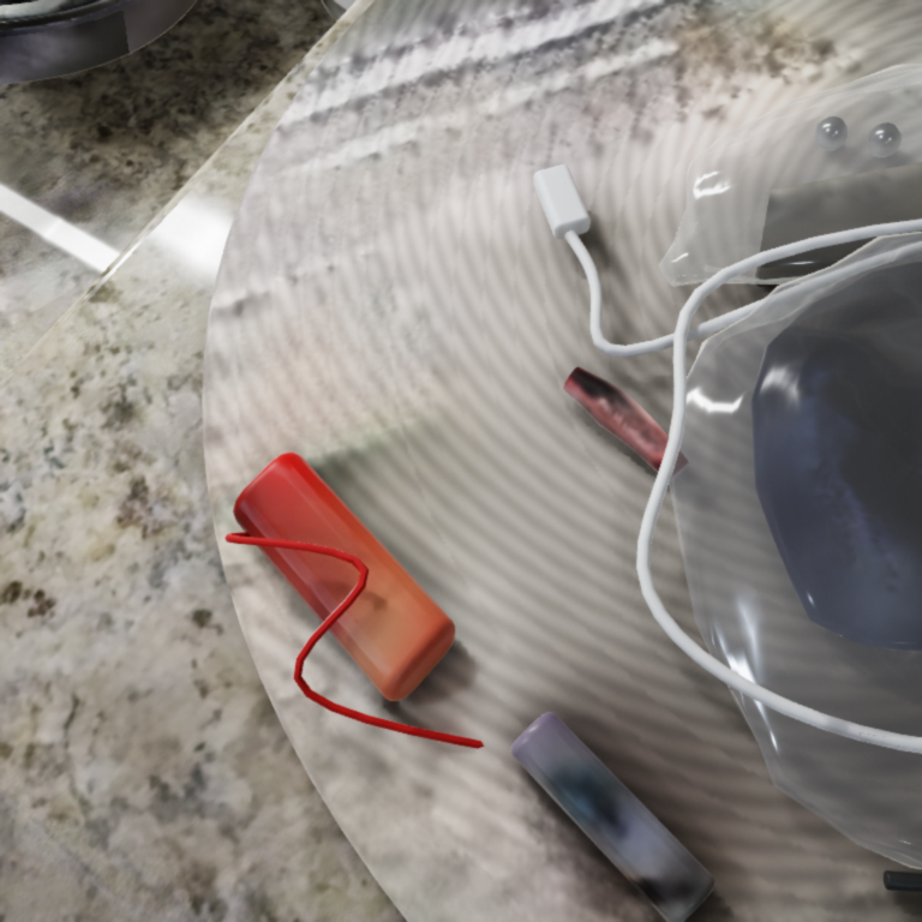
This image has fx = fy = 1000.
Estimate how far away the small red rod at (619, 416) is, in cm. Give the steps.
True span ~ 1.1 cm
Edge pixels: (607, 430), (634, 399)
Apparent span = sqrt((634 - 607)**2 + (430 - 399)**2) = 41 px
Distance from the camera = focal length * true span / apparent span = 1000 * 1.1 / 41 = 26.8 cm
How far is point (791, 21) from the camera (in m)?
0.329
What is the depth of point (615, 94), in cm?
32.6
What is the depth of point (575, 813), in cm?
22.4
